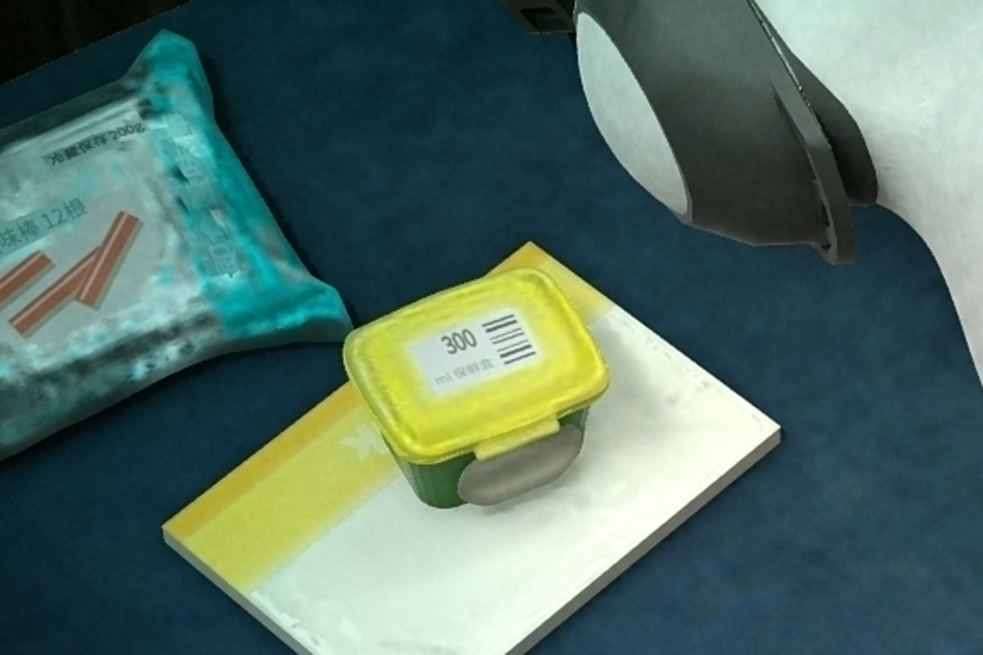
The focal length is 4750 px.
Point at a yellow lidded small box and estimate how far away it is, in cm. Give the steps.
Location: (495, 376)
Edge pixels: (384, 440), (591, 337)
Span in pixels = √((591 - 384)² + (440 - 337)²) = 231 px
Actual span ≈ 9.5 cm
Depth = focal length × actual span / span in pixels = 4750 × 9.5 / 231 = 195.3 cm
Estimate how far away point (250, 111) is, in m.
2.08
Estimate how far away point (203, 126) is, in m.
2.05
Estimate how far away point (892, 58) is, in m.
1.36
